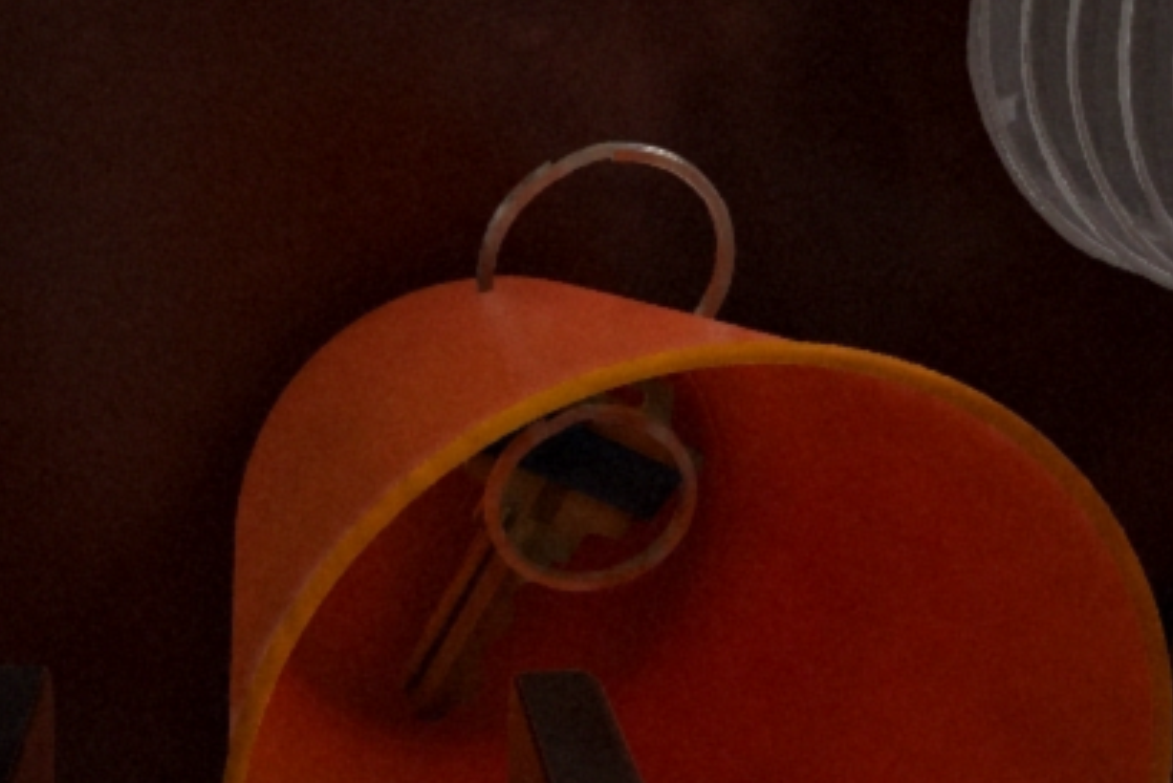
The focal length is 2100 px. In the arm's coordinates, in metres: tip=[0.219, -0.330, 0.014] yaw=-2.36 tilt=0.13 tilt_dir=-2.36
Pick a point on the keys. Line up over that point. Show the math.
Keys: at (612, 460)
Spot straight below the gripper: (232, 608)
Error right in the image ≈ 0.042 m
Error up in the image ≈ 0.009 m
Image right, in the arm's axes = (cos(yaw), sin(yaw)) = (cos(-2.36), sin(-2.36)) = (-0.710, -0.704)
Image up, in the arm's axes = (-sin(yaw), cos(yaw)) = (0.704, -0.710)
Move = error right × image right + error up × image up = 0.042 × (-0.710, -0.704) + 0.009 × (0.704, -0.710) = (-0.023, -0.036) m
Target = tip + move = (0.219, -0.330) + (-0.023, -0.036) = (0.196, -0.366) m
Length of the move = √((-0.023)² + (-0.036)²) = 0.043 m
Lined up before the move (within 0.02 m)? 0.043 ≥ 0.02, so no
